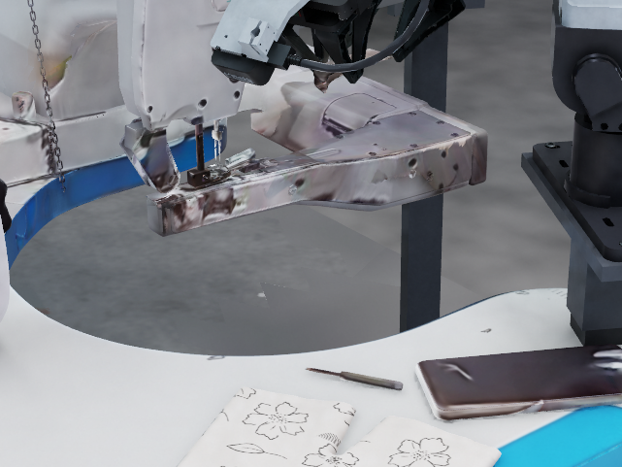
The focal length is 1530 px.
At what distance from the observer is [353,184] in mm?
1475

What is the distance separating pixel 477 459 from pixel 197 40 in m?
0.455

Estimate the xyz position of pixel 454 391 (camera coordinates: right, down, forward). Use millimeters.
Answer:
(106, 117, 1133)

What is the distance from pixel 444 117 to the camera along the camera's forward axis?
1583 mm

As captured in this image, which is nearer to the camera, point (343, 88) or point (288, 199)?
point (288, 199)

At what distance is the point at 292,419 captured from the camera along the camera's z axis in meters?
1.105

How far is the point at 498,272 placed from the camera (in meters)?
2.978

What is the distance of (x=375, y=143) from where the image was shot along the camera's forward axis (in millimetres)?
1510

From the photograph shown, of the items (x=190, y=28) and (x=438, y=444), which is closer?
(x=438, y=444)

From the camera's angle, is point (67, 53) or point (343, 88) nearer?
point (67, 53)

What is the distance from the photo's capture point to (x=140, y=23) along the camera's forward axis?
127.4cm

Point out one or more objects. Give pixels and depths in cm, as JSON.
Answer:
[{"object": "dark smartphone", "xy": [497, 385], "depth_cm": 114.0}, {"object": "thin screwdriver", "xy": [394, 385], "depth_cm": 115.0}]

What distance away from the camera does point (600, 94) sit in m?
1.092

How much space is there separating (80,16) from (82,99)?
11.0cm

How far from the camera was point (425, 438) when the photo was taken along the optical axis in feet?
3.536

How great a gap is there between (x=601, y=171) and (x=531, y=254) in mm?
1924

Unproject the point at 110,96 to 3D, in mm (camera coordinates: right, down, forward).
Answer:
(-203, -138, 1550)

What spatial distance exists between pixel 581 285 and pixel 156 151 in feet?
1.281
